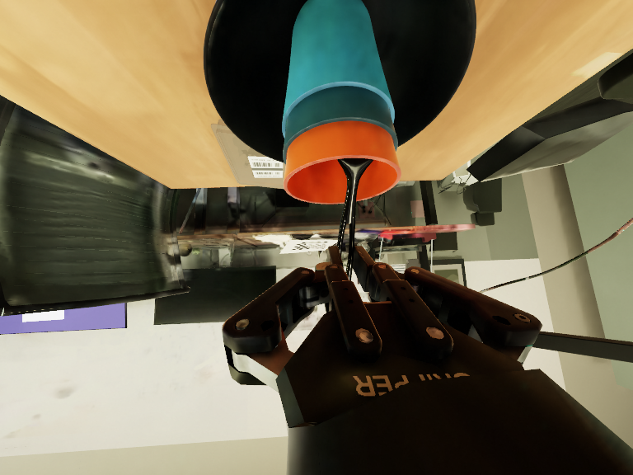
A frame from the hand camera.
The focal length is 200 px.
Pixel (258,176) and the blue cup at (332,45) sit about 10.2 inches from each other.
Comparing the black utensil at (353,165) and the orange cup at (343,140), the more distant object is the black utensil.
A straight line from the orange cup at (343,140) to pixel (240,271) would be 58.5 inches long.
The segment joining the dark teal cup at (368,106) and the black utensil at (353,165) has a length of 1.4 inches.
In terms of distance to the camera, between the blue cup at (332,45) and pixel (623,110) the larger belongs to pixel (623,110).
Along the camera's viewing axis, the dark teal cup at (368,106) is 4.2 inches out.
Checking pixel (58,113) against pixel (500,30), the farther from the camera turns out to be pixel (58,113).
